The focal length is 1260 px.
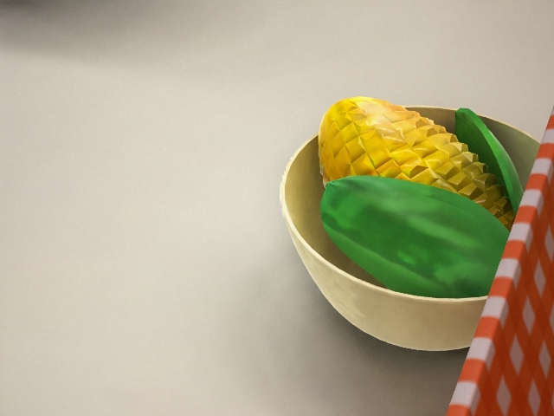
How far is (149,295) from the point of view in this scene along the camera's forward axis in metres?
0.360

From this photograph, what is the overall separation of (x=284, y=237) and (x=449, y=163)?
0.069m

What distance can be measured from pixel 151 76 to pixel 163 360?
135 mm

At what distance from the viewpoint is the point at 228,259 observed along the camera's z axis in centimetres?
37.3

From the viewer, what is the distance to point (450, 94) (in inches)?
17.36

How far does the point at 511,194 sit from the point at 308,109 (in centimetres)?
11.8

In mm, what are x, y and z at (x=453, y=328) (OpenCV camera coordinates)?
(45, 30, 318)

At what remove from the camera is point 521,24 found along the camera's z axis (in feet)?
1.567

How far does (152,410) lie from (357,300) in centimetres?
6.1

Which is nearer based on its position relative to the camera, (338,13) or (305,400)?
(305,400)

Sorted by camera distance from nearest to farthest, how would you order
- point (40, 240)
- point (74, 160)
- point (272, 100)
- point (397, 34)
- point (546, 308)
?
point (546, 308) → point (40, 240) → point (74, 160) → point (272, 100) → point (397, 34)

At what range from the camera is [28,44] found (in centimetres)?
45.8

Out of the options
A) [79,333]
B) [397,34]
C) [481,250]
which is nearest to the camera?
[481,250]

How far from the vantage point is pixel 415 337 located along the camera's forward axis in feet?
1.066

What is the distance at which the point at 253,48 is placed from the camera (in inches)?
18.11

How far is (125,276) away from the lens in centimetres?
36.6

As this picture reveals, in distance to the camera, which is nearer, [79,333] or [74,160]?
[79,333]

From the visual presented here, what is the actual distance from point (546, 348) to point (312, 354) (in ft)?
0.381

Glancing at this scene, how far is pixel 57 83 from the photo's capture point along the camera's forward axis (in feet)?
1.441

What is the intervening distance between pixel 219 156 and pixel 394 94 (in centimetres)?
7.1

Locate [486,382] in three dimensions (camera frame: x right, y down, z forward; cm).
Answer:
(3.5, 2.9, 20.7)

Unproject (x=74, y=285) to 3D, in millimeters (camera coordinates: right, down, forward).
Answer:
(-58, 22, 363)

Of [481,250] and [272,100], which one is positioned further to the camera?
[272,100]
